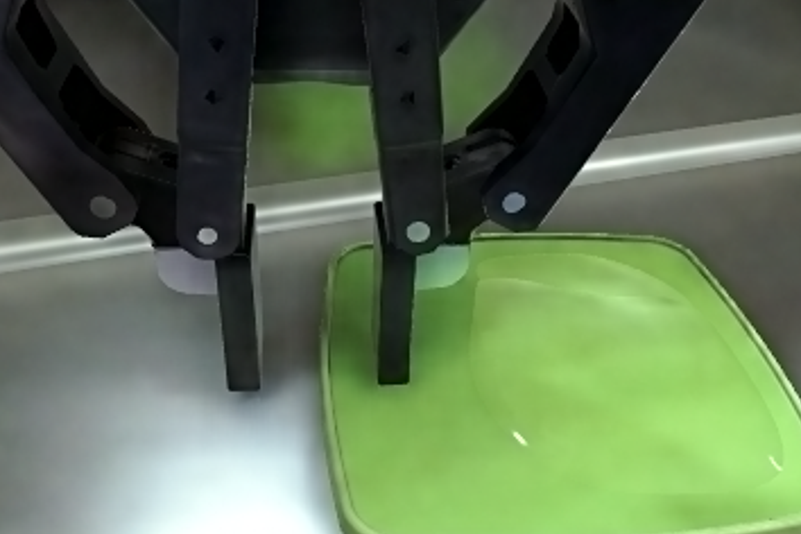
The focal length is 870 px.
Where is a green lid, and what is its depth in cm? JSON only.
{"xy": [478, 455], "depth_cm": 18.0}
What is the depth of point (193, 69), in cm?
13.8
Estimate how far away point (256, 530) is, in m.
0.169
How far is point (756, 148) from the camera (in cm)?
30.0
